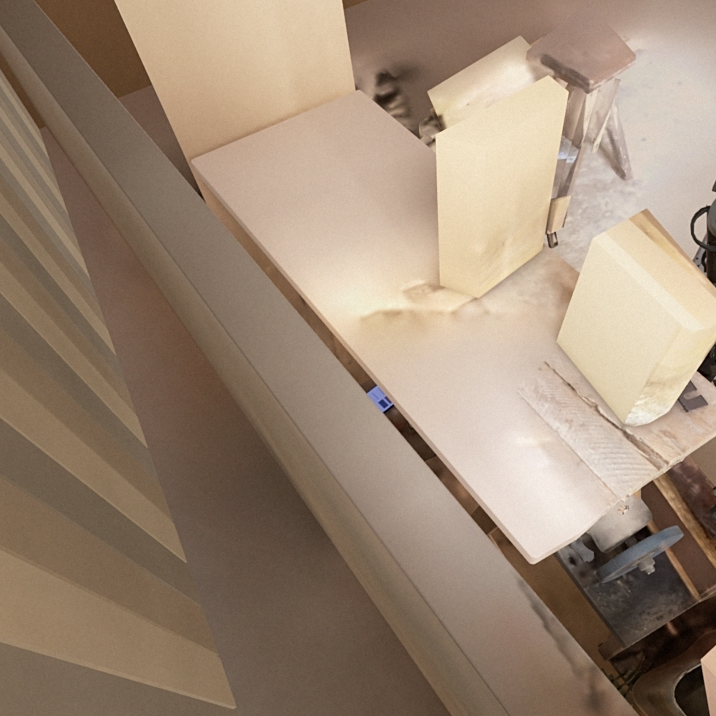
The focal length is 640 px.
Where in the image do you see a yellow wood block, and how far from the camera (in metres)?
(628, 314), 0.671 metres

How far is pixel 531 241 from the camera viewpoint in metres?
0.889

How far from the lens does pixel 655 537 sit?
89.5 centimetres

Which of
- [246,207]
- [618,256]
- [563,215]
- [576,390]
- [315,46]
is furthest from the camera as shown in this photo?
[315,46]

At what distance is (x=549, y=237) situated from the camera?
0.928 m

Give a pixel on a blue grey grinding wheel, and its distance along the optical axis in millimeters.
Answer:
[660,543], 890 millimeters

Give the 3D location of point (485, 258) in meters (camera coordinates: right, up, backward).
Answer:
(0.167, 0.129, -0.837)

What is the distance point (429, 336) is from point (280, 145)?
0.488m

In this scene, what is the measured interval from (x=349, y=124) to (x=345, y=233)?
26.1cm

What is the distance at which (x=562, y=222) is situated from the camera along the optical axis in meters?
0.875

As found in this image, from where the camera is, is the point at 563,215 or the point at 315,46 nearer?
the point at 563,215

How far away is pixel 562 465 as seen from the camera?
752 millimetres

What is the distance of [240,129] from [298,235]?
29.8 cm

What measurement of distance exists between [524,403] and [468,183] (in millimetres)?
277

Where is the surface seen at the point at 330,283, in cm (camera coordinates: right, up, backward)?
(-4.1, 11.0, -94.5)

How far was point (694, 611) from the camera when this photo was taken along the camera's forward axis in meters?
1.185

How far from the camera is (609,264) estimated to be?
26.17 inches

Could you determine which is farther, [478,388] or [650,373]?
[478,388]

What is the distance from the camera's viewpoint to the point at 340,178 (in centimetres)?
106.3
